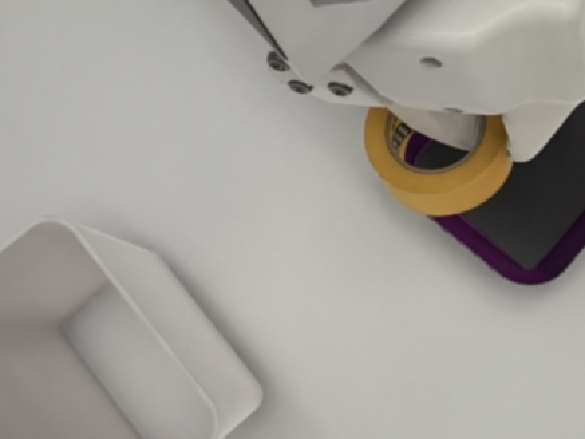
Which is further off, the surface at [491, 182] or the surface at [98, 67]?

surface at [98, 67]

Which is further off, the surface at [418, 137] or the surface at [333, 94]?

surface at [418, 137]

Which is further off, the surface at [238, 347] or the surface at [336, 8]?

surface at [238, 347]

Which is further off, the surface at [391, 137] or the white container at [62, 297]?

white container at [62, 297]

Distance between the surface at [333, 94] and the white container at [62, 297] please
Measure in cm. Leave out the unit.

20.7

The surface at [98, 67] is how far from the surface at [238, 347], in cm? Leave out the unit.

14.0

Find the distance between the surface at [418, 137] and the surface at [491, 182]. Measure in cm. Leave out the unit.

12.8

